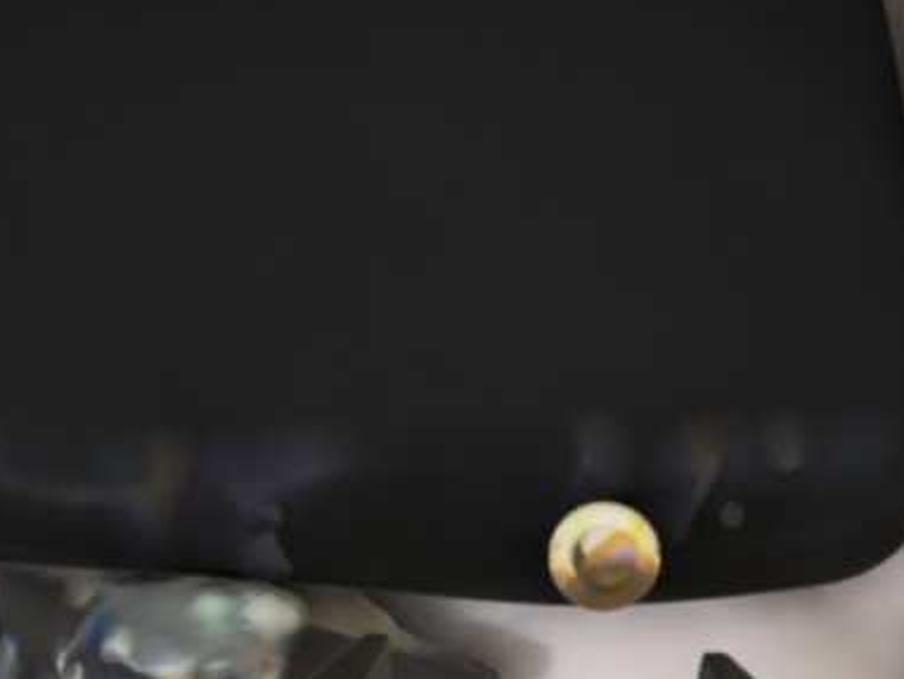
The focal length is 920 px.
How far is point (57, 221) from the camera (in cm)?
16.3
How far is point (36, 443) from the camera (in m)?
0.153
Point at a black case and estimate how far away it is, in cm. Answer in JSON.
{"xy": [143, 114], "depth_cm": 16.8}
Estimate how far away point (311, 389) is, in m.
0.156
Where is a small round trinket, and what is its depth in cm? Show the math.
Location: (588, 568)
Edge pixels: (549, 557), (660, 557)
Size in pixels = 660 - 549 = 111 px
Actual size ~ 1.8 cm
Depth = focal length * actual size / size in pixels = 920 * 1.8 / 111 = 14.9 cm
